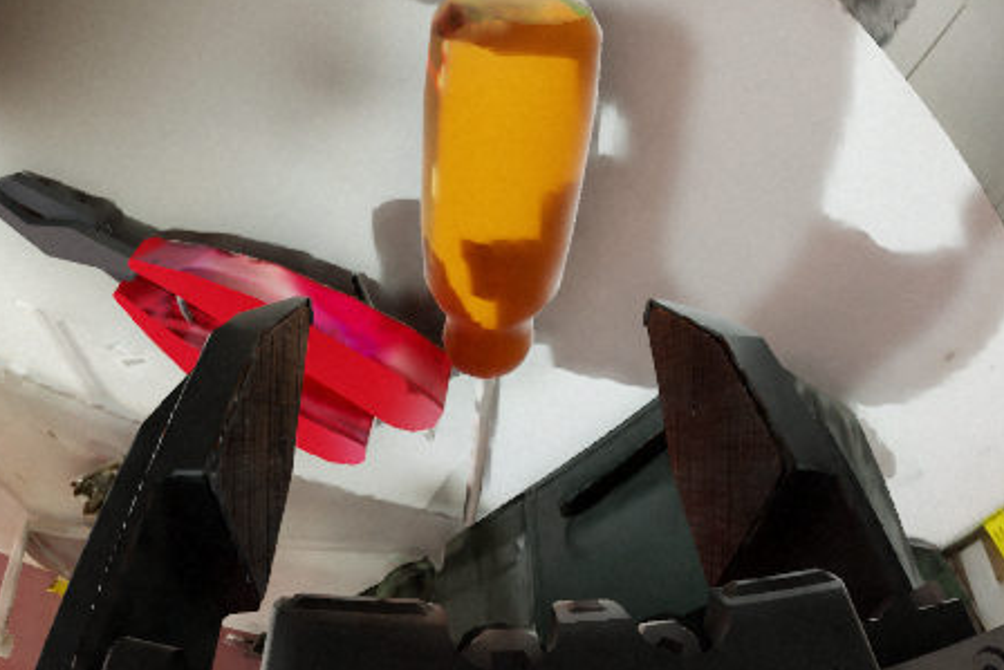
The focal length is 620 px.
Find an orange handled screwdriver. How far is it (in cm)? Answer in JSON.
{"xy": [498, 75], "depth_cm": 8.3}
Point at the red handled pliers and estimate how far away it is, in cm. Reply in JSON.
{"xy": [364, 388], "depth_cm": 14.3}
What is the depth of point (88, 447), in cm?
21.2
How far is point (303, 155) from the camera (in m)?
0.13
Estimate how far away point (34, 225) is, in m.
0.13
